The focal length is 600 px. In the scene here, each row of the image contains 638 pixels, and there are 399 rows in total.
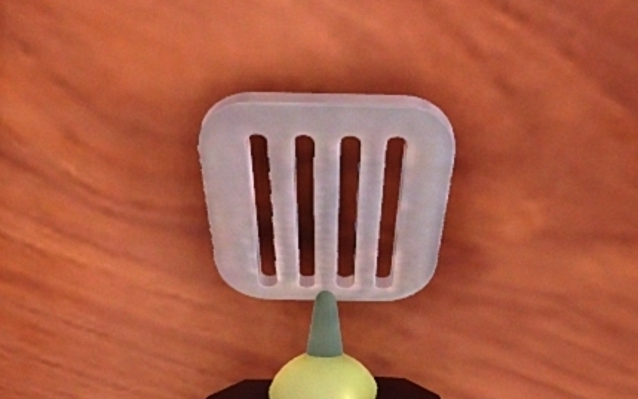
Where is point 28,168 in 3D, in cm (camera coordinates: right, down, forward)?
(-4.7, -0.5, 9.9)

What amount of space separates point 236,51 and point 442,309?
0.059 meters

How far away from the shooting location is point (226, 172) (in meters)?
0.080

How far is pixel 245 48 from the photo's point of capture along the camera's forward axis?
0.089 m

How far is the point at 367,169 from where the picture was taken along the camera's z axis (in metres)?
0.079

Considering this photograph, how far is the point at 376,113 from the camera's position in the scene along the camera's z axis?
7.4 centimetres

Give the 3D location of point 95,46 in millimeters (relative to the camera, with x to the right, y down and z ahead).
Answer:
(-33, -22, 89)

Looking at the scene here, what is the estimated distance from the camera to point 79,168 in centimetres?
9.9

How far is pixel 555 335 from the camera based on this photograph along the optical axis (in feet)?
0.373

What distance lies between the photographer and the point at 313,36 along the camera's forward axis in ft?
0.288

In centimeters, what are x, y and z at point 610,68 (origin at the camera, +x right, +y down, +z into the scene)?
(4.4, -2.0, 8.9)

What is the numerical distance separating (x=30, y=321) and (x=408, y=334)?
0.072m

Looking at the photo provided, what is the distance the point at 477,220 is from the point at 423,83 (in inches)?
1.04

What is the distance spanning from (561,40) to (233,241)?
5.6cm

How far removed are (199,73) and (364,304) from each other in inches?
2.00

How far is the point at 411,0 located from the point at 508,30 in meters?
0.015

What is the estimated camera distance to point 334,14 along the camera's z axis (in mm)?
86

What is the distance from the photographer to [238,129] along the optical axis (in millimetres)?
76
